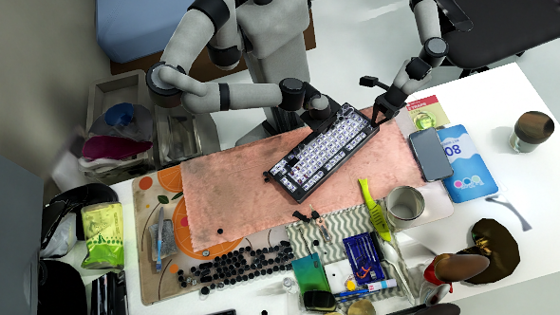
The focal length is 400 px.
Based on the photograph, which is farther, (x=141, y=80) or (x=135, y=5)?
(x=135, y=5)

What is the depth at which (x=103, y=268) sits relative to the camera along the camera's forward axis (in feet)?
3.591

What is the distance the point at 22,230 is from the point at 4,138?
17.15 inches

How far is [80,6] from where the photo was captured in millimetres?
2014

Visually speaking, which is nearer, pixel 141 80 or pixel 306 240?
pixel 306 240

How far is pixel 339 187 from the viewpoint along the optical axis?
1.141 m

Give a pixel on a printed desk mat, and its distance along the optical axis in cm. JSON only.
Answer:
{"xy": [148, 194], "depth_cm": 124.2}

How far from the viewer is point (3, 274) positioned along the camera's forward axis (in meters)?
0.819

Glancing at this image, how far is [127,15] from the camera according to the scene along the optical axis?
203.9 cm

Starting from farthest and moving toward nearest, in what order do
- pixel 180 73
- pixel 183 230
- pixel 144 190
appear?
pixel 144 190 → pixel 183 230 → pixel 180 73

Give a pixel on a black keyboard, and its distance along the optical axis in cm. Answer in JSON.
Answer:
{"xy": [295, 180], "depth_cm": 115.2}

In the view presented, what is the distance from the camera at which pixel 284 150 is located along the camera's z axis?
1227 millimetres

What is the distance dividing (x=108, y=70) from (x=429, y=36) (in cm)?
169.6

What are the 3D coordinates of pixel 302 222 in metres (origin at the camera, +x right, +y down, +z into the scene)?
(0.063, 0.182, 1.114)

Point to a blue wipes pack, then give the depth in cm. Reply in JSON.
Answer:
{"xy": [459, 149], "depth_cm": 112.0}

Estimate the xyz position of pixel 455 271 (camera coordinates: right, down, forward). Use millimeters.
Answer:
(371, 242, 843)

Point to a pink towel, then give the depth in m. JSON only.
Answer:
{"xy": [207, 180], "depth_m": 1.224}

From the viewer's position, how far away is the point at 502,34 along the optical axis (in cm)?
158.2

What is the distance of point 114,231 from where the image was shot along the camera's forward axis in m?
1.160

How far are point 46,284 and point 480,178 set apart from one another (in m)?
1.228

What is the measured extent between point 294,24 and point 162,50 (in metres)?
1.254

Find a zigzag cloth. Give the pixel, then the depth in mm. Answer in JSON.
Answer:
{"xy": [336, 225], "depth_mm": 1093}
